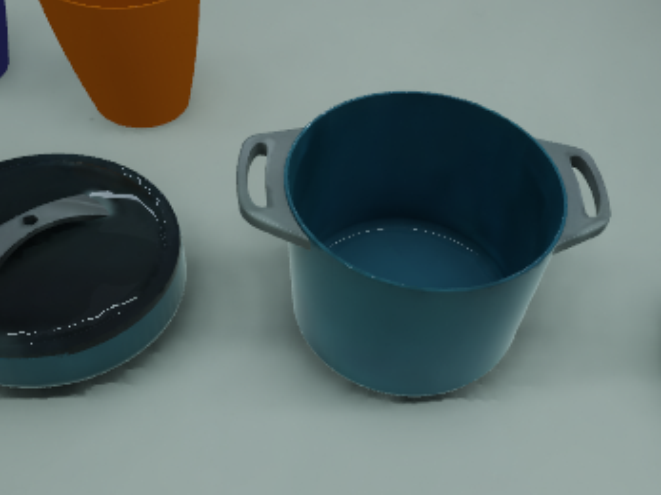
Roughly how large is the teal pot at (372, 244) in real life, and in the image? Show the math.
Physical size ≈ 13.6 cm
Opposite edges: (291, 295), (577, 148)
Size in pixels = sqrt((577 - 291)^2 + (295 - 148)^2) = 322 px
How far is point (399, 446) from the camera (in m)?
0.33
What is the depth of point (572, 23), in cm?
54.0
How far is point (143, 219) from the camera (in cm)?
33.2
